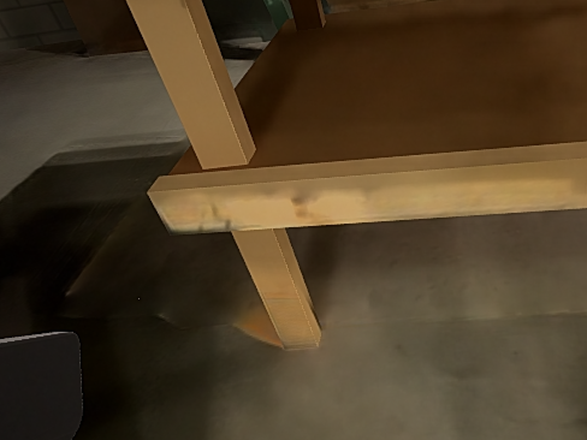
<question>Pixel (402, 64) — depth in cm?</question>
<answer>That's 88.0 centimeters.</answer>
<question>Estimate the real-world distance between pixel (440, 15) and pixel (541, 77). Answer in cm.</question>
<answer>It's about 44.4 centimeters.</answer>
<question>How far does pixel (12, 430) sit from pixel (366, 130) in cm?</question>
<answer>About 70.0 centimeters.</answer>
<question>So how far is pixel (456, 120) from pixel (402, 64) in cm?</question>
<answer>About 26.5 centimeters, straight-line.</answer>
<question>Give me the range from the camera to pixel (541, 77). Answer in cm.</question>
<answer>70.4 centimeters from the camera.</answer>
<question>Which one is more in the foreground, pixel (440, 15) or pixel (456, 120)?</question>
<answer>Pixel (456, 120), it seems.</answer>
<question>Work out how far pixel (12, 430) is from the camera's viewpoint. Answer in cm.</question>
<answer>Around 7.0 centimeters.</answer>
